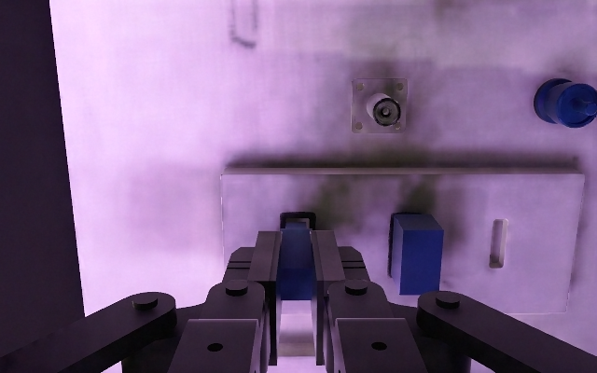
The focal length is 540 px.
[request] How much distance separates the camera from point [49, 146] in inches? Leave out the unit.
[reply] 7.2
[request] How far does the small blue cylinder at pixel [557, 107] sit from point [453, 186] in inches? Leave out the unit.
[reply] 1.5
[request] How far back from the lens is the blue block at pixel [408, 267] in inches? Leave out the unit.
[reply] 6.4
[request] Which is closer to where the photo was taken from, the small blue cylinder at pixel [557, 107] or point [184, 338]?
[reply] point [184, 338]
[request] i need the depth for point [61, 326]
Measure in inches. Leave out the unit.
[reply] 7.9
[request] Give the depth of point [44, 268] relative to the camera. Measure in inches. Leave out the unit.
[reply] 7.7
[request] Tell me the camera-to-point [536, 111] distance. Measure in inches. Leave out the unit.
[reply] 6.8
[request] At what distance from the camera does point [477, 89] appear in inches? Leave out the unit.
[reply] 6.8
